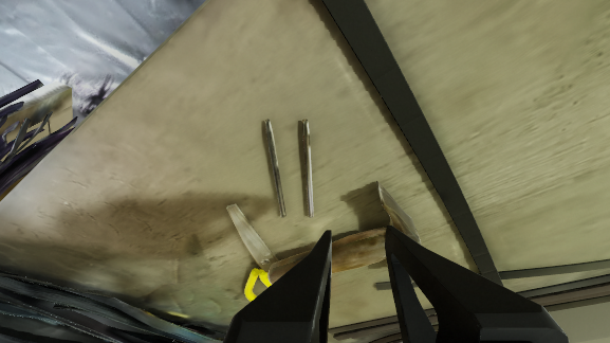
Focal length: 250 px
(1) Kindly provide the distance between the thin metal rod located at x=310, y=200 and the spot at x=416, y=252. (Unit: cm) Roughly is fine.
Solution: I'd say 12 cm.
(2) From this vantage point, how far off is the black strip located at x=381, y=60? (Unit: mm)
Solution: Approximately 130 mm.
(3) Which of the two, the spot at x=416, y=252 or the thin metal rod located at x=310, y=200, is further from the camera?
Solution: The thin metal rod located at x=310, y=200 is further.
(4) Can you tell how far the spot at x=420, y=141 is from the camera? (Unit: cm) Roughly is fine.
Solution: The camera is 16 cm from the spot at x=420, y=141.
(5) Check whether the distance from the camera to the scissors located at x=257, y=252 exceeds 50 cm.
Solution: no
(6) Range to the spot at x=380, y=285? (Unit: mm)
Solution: About 295 mm.
